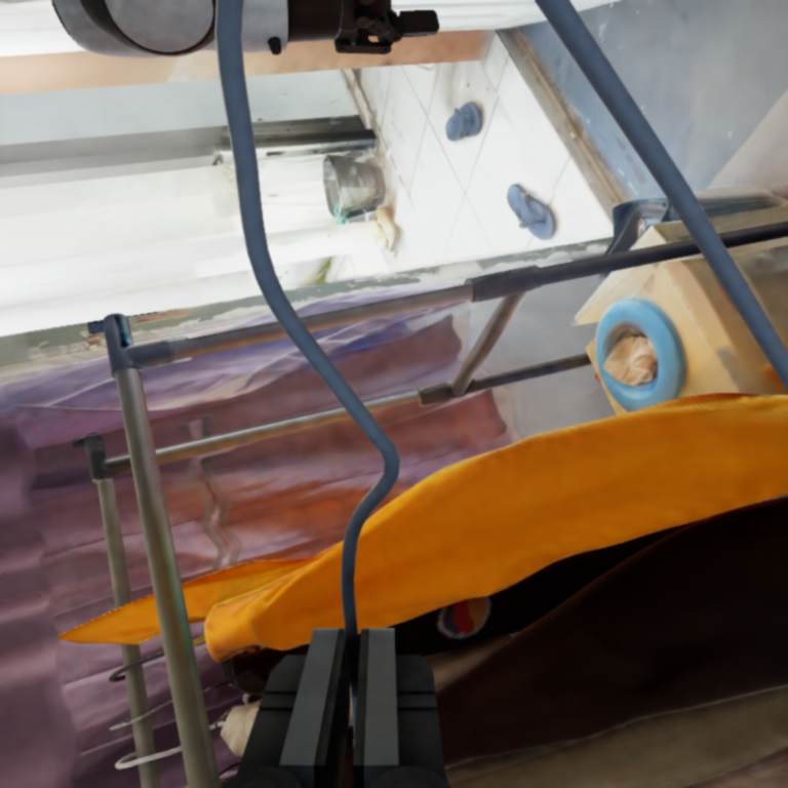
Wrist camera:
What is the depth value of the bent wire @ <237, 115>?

0.062 m

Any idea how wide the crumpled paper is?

0.071 m

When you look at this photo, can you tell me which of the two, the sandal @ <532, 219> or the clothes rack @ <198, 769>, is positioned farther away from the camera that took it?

the sandal

